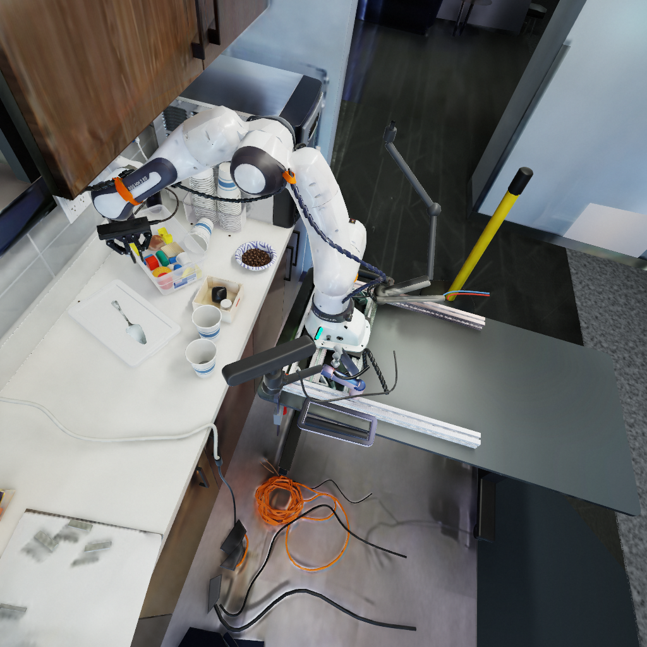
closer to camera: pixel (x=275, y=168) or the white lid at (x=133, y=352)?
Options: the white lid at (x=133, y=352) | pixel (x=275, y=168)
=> pixel (x=275, y=168)
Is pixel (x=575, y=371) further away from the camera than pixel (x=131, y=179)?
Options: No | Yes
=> Yes
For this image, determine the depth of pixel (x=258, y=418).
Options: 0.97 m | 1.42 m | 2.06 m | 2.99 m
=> 2.06 m
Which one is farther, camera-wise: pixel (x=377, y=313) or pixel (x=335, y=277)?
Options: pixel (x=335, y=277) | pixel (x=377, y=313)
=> pixel (x=377, y=313)
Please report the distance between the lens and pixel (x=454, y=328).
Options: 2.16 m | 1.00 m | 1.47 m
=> 1.47 m
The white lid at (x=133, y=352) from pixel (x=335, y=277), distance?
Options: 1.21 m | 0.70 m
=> 0.70 m
